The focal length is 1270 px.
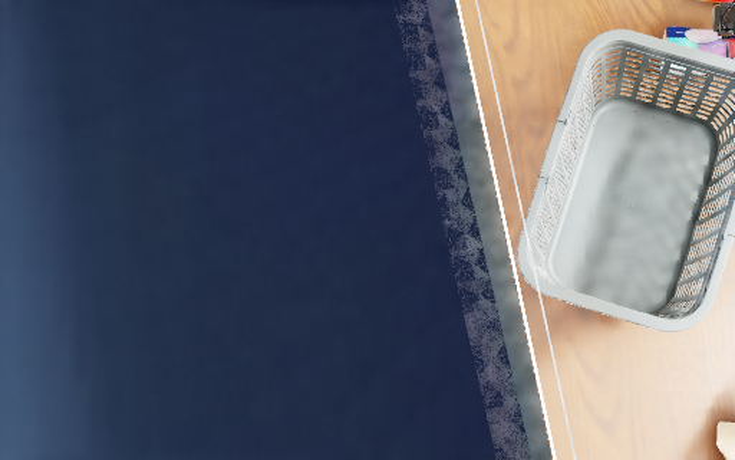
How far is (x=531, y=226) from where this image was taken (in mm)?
1959

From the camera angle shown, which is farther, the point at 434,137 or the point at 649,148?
the point at 434,137

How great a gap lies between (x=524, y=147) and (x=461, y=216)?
0.756 metres

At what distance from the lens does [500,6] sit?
7.581 ft

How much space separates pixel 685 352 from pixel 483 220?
901 millimetres

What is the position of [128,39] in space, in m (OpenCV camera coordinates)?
(-0.601, -0.479, 3.185)

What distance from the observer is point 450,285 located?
2.988 m

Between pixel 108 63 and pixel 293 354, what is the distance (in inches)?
34.38

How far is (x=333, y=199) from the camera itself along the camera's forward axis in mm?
3056

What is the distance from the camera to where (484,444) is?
9.586ft

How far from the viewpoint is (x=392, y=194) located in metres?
3.039

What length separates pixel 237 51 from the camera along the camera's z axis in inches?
123.78

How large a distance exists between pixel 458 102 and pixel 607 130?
0.862 meters

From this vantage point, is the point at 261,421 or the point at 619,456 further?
the point at 261,421

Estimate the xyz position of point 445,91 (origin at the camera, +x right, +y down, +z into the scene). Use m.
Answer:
(0.189, -0.335, 3.061)

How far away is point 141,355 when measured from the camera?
3057 millimetres

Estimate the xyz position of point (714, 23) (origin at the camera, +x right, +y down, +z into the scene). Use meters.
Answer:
(0.565, -0.336, 2.063)

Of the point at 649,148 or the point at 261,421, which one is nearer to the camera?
the point at 649,148

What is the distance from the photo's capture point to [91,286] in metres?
3.099

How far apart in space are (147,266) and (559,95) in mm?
1247

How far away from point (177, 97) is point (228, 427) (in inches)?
32.42
